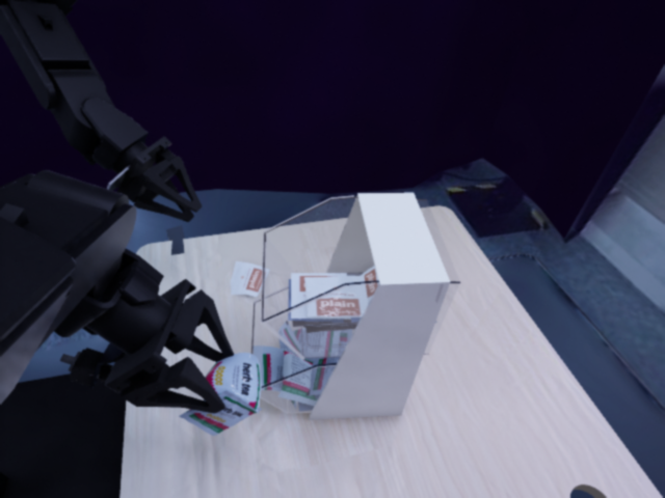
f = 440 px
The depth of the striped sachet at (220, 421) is 0.44m.
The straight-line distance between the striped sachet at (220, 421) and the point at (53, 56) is 0.52m.
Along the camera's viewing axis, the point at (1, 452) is 0.94m out.
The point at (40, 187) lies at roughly 0.31m from the camera.
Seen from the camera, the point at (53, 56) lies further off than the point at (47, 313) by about 0.39m.
